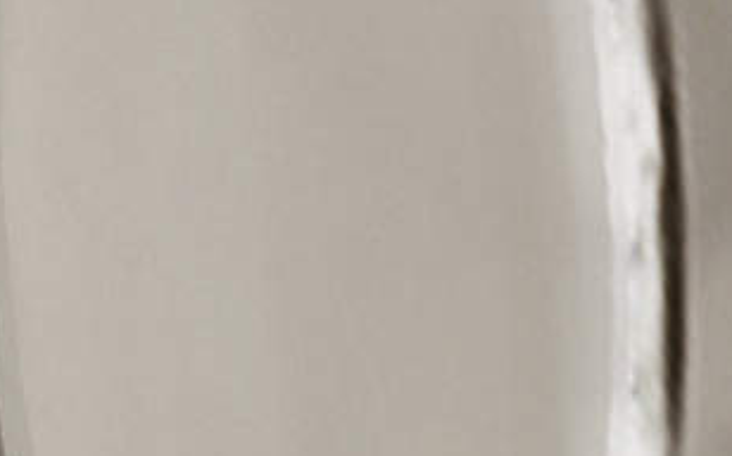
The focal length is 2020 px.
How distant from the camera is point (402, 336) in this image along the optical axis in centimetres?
21.4

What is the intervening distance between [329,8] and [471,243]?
0.128ft

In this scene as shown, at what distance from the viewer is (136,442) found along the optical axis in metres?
0.299

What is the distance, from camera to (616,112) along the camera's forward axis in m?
0.172

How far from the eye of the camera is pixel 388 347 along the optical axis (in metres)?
0.217

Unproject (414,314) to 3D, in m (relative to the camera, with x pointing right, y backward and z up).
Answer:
(0.005, -0.211, -0.009)

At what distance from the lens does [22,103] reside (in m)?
0.340

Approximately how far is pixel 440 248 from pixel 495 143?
0.054 ft

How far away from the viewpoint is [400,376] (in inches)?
8.47

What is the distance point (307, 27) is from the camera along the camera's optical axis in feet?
0.751

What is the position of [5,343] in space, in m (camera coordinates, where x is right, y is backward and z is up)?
(-0.064, -0.358, -0.021)

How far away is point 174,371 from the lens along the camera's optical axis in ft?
0.921

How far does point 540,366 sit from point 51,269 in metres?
0.160

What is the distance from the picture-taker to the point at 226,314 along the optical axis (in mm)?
260

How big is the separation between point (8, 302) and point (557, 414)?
189 millimetres

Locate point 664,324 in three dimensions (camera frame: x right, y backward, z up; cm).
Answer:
(2.5, -16.9, -0.8)
